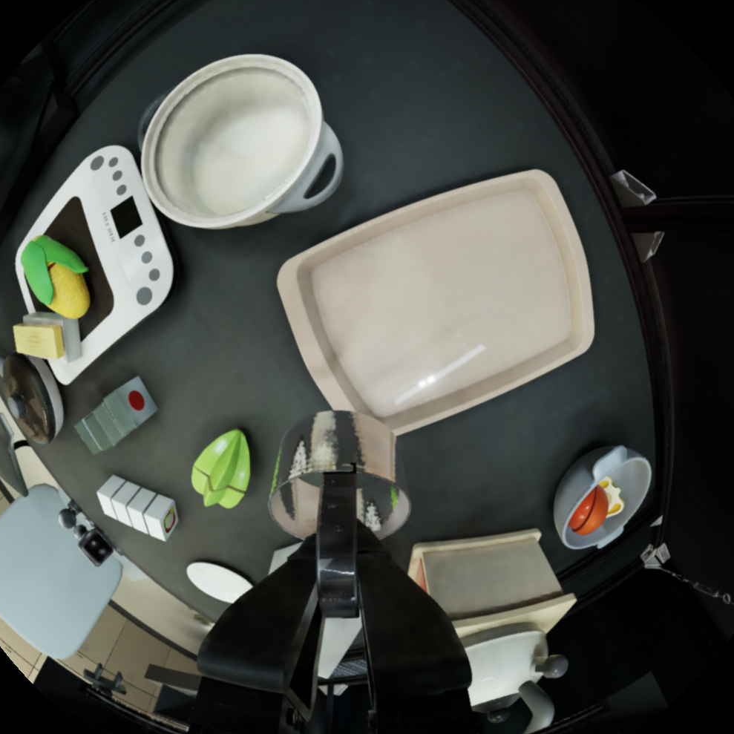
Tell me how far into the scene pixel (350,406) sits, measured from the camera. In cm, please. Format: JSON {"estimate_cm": 22.7}
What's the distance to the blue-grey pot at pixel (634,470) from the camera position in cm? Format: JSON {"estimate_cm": 24.1}
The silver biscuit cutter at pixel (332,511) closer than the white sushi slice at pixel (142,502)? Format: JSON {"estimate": true}
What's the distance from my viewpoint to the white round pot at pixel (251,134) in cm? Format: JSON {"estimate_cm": 17.2}
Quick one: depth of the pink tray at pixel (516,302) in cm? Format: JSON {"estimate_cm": 21.3}
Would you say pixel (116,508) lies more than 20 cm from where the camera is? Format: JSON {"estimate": true}
